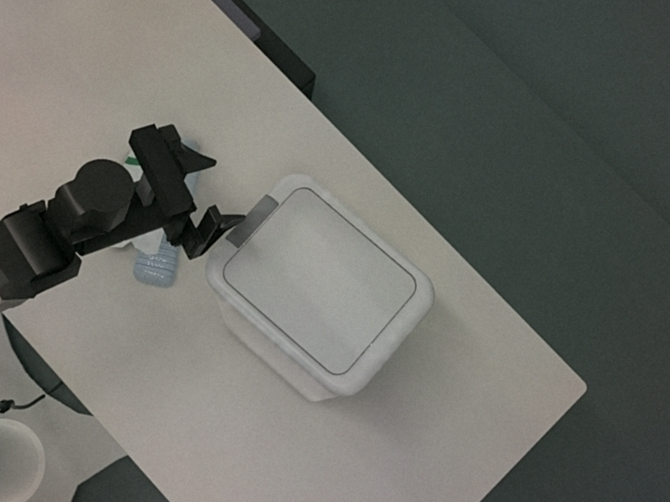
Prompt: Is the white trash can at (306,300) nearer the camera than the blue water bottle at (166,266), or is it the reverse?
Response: The white trash can

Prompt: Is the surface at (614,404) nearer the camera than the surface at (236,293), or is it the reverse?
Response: The surface at (236,293)

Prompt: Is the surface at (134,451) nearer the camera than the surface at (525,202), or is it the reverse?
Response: The surface at (134,451)

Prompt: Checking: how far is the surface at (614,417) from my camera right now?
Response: ~2.19 meters

